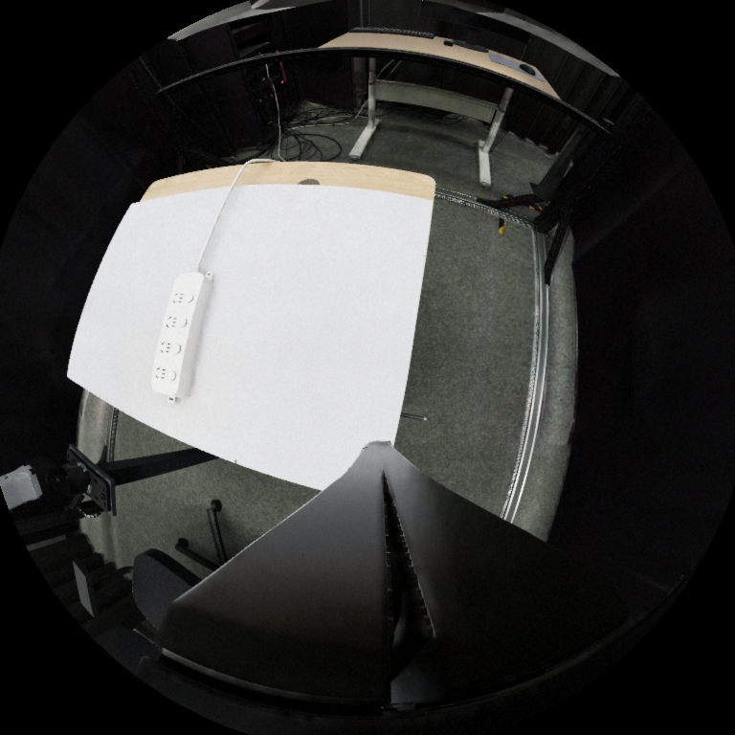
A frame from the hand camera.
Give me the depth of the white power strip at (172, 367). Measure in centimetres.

~33.3 cm.

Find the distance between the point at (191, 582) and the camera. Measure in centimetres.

~47.5 cm.

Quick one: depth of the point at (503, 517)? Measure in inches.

~34.8 in.

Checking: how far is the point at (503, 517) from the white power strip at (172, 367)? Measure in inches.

~47.3 in.

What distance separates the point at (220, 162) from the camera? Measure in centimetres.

~105.6 cm.

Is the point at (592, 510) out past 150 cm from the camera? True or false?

False.

